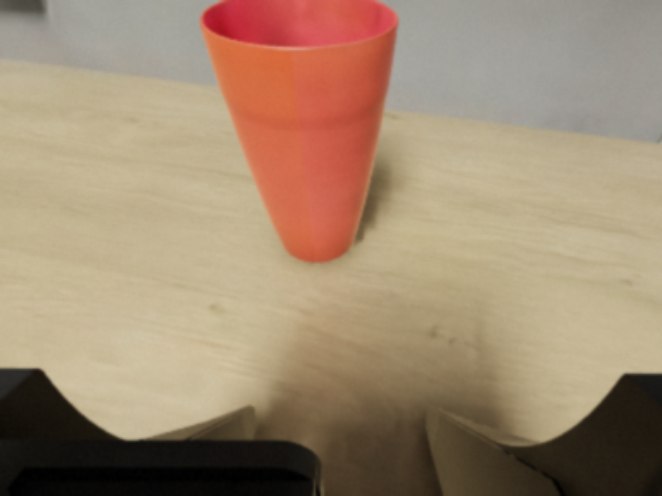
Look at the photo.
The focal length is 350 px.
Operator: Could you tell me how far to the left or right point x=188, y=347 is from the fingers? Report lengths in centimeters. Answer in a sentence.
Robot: The left/right displacement of point x=188, y=347 relative to the tool tip is 8.2 centimeters to the left.
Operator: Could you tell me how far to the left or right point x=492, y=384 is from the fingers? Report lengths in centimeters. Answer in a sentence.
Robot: The left/right displacement of point x=492, y=384 relative to the tool tip is 7.5 centimeters to the right.
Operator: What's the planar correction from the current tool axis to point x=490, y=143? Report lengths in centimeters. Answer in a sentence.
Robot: To center point x=490, y=143 on the tool axis, the gripper moves 13.7 centimeters to the right and 7.5 centimeters up.
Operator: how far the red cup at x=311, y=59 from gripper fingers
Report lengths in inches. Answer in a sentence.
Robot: The red cup at x=311, y=59 lies roughly 5.5 inches from the fingertips.
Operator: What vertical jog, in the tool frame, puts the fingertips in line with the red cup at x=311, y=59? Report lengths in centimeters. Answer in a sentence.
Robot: The up/down move of the end effector in its own frame that lines it up with the red cup at x=311, y=59 is 13.7 centimeters up.
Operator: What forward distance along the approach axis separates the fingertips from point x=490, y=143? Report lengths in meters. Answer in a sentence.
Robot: The approach depth from the fingertips to point x=490, y=143 is about 0.234 meters.
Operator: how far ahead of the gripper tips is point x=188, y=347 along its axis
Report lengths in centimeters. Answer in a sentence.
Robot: Only counting the approach direction, point x=188, y=347 is forward of the fingertip plane by 4.0 centimeters.
